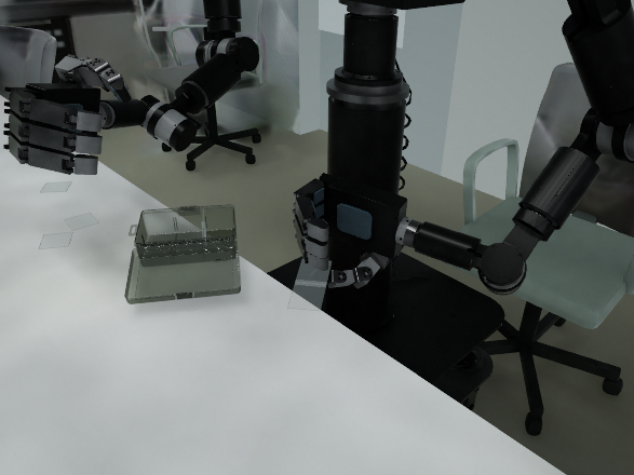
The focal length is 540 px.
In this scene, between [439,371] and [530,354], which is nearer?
[439,371]

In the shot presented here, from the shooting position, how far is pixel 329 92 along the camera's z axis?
1046 mm

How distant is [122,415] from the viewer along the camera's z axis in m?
0.650

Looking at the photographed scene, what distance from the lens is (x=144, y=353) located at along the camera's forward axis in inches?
29.11

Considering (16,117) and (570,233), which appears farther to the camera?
(570,233)

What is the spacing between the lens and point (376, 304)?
126.4 cm

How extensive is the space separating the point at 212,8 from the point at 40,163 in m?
0.599

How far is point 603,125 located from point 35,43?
1754 millimetres

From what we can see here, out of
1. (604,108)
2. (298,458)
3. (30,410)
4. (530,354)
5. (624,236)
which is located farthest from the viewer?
(530,354)

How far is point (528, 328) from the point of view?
1649mm

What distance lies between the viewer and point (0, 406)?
664 mm

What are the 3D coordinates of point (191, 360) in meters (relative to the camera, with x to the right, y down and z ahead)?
(-0.165, 0.162, 0.728)

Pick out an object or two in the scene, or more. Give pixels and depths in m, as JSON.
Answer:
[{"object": "clear divider", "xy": [302, 293], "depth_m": 0.796}, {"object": "clear grey plastic box", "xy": [174, 242], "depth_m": 0.891}]

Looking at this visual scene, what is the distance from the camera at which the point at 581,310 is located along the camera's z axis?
49.51 inches

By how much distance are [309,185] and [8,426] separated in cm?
50.2

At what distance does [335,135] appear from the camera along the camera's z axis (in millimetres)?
1076

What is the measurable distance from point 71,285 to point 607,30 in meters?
0.833

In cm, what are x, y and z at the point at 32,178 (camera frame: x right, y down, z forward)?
(-60.7, -12.6, 121.0)
